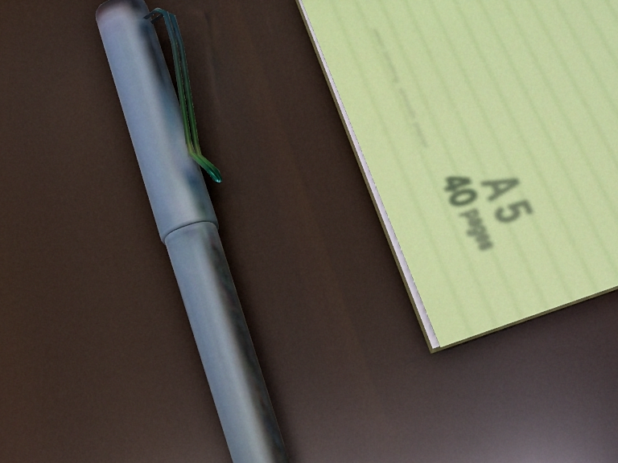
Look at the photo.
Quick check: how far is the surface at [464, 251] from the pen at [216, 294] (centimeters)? About 5.5 cm.
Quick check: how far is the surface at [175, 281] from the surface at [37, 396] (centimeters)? About 4.0 cm.
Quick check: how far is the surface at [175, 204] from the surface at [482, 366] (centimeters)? About 7.6 cm.
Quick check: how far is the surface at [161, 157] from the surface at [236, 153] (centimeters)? About 2.2 cm.
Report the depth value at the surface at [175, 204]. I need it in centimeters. About 18.5 cm.
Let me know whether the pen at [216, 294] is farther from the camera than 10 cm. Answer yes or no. Yes.
